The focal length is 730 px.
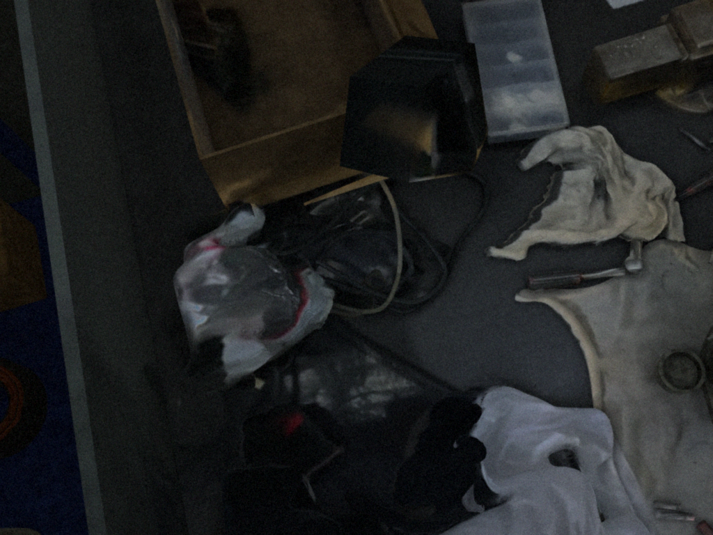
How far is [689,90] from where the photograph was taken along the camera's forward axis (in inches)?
37.90

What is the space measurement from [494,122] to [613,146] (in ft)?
0.501

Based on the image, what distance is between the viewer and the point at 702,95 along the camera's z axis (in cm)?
97.5

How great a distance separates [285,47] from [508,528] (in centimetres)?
67.2

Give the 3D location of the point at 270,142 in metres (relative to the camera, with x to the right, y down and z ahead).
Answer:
(-0.094, -0.137, 0.802)

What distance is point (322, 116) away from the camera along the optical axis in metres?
0.963

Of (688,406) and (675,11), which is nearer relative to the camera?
(688,406)

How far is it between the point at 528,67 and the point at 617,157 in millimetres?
169

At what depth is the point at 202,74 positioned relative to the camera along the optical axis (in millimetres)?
996

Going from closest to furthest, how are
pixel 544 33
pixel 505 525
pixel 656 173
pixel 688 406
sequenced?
pixel 505 525 → pixel 688 406 → pixel 656 173 → pixel 544 33

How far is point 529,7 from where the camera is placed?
1010mm

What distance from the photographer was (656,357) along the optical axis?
873mm

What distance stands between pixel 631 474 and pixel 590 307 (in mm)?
199

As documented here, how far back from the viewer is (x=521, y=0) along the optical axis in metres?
1.014

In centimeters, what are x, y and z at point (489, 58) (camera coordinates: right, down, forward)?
(17.9, -28.2, 98.7)

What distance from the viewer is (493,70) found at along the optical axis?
981mm
